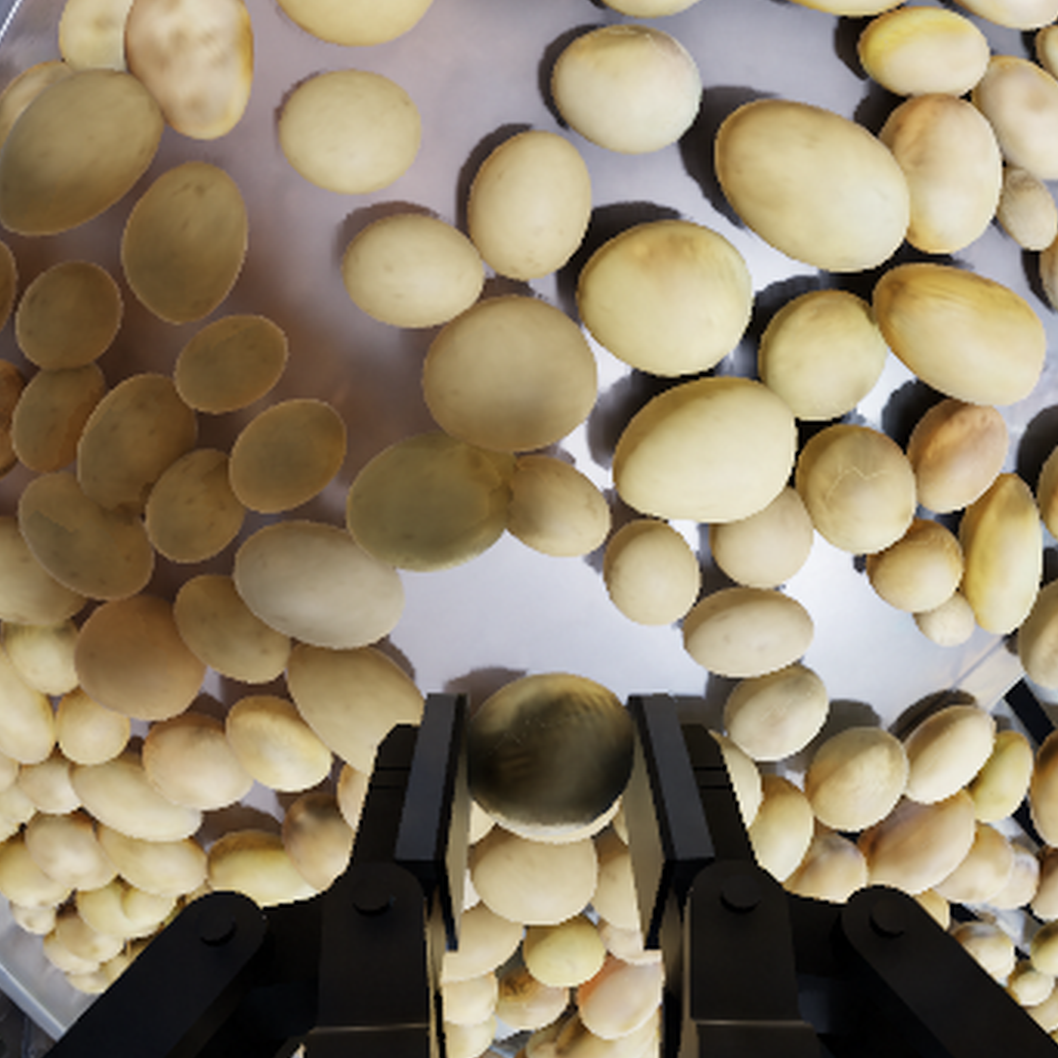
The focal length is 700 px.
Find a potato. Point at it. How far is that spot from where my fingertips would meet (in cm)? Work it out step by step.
Where the fingertips would meet: pixel (548, 761), depth ≈ 11.5 cm
Potato: pixel (542, 784), depth ≈ 10.3 cm
Ahead = object depth - fingertip depth = 10.3 - 11.5 = -1.2 cm
Right of the fingertips ≈ -0.1 cm
Down from the fingertips ≈ 0.1 cm
Total distance = √(ahead² + right² + down²) = √((-1.2)² + (-0.1)² + 0.1²) = 1.2 cm
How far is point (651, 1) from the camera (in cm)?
11.3
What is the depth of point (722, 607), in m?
0.183
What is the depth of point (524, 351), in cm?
14.4
